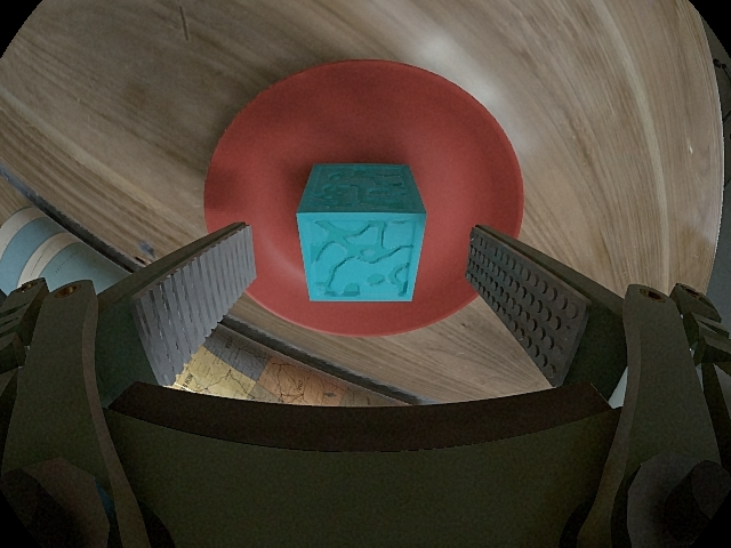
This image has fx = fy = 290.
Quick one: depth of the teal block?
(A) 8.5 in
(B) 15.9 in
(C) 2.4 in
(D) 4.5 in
D

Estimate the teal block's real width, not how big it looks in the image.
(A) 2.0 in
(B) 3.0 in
A

